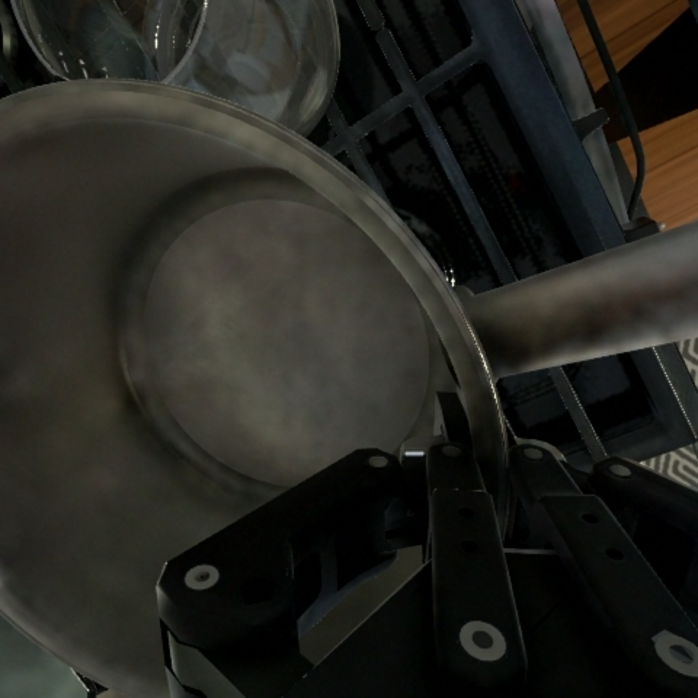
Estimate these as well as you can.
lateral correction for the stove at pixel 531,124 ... Right: 6.5 centimetres
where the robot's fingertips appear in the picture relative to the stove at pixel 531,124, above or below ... Below
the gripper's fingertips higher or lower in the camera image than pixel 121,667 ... Higher
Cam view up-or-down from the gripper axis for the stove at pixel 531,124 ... Up
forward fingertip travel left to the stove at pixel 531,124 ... 19.8 centimetres
